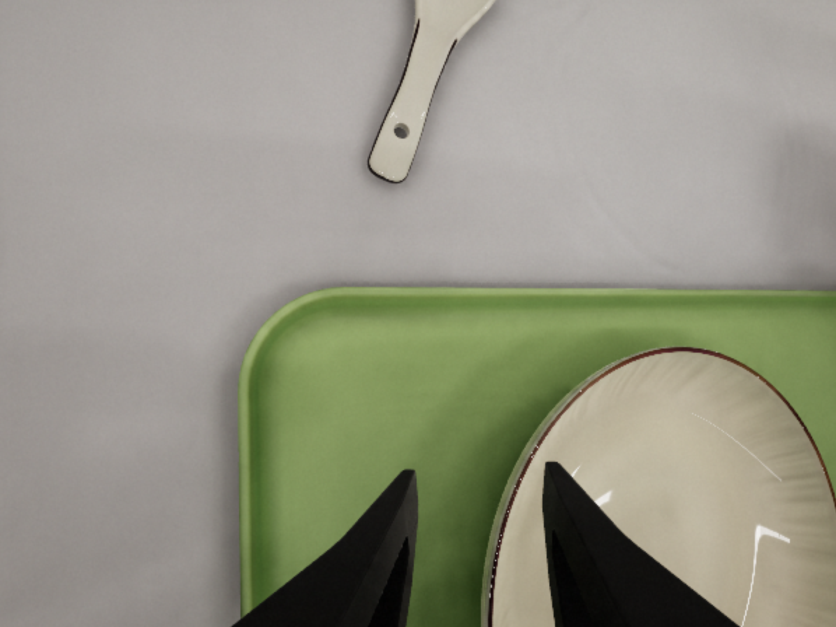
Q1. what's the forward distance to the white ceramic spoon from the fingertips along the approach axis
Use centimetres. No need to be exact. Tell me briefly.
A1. Something like 12 centimeters.

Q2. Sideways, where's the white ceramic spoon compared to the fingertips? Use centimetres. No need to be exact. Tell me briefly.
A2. I'd say 3 centimeters to the left.

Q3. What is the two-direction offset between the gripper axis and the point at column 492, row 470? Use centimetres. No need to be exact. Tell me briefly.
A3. It's 1 centimeter to the right and 5 centimeters down.

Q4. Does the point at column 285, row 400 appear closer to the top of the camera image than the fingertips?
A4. Yes.

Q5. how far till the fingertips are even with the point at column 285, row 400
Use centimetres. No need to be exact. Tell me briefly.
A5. 5 centimeters or so.

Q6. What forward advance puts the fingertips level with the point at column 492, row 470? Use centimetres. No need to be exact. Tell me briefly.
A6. 6 centimeters more.

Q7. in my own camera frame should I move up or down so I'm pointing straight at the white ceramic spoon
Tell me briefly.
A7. Should be up.

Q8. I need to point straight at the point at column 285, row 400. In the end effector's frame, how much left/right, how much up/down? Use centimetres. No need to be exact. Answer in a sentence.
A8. It's 7 centimeters to the left and 1 centimeter down in the gripper's frame.

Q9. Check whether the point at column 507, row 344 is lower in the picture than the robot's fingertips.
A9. No.

